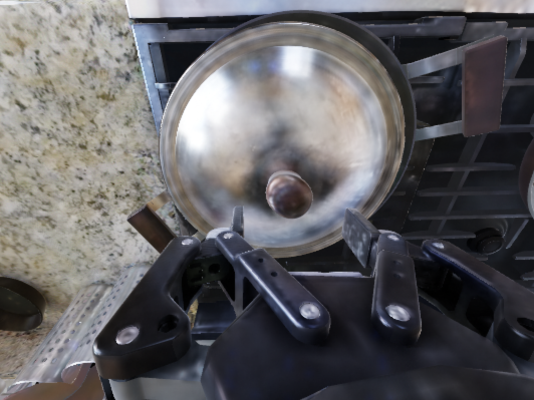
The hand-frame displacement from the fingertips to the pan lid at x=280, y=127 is 0.3 cm left, 5.5 cm up and 6.5 cm forward.
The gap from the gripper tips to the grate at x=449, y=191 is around 33.9 cm.
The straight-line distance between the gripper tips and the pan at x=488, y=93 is 19.8 cm.
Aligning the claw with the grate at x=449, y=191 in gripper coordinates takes 27.7 cm right and 5.1 cm down.
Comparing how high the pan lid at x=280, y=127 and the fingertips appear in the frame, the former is higher.
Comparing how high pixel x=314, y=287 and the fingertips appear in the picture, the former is lower.
